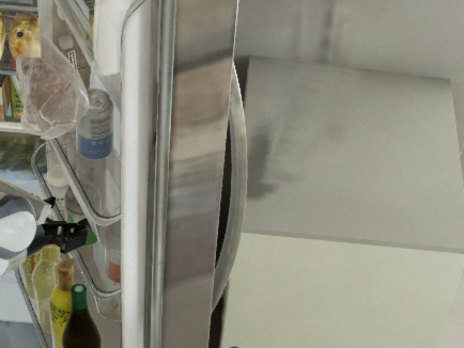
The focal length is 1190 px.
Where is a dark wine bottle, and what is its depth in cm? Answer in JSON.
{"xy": [87, 333], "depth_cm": 215.7}
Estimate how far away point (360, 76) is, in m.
3.01
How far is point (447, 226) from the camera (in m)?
2.67
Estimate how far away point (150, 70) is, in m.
1.70
